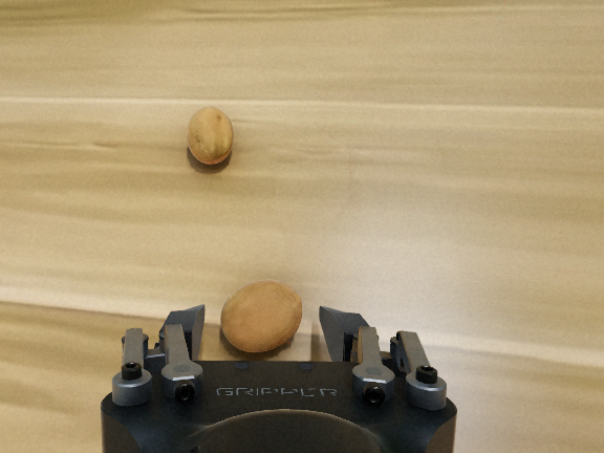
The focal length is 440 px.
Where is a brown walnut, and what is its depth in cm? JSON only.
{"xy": [263, 301], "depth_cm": 21.8}
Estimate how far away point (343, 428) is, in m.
0.09
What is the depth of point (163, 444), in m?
0.10
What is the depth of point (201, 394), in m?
0.12
